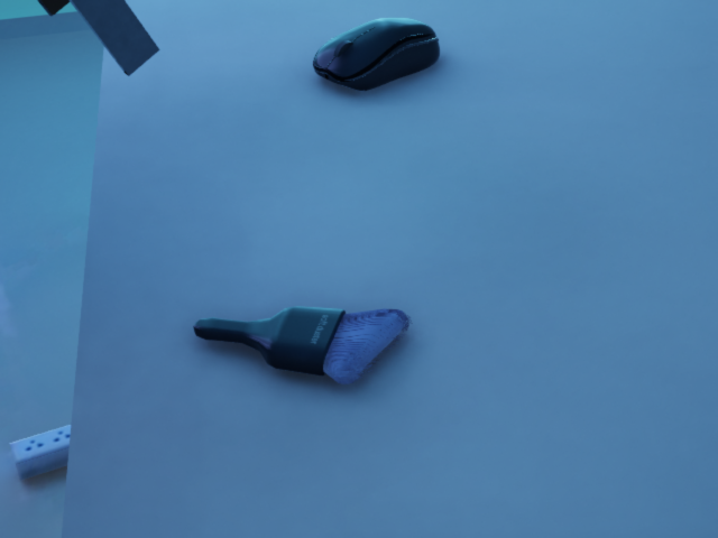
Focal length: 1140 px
How far away does the small black brush near 348,353 sit from the point where this was shot? Reply in plain English.
Answer:
The small black brush near 348,353 is at a depth of 21.4 in.
How far away does the long white power strip near 44,448 sit from the point where this was shot? Reply in plain English.
Answer:
The long white power strip near 44,448 is at a depth of 62.7 in.
How far away does the black computer mouse near 404,47 sit from the point where this was shot? Reply in plain English.
Answer:
The black computer mouse near 404,47 is at a depth of 33.0 in.
How far away does the surface at 62,5 sit from the point where this was shot? Reply in plain English.
Answer:
The surface at 62,5 is at a depth of 19.8 in.
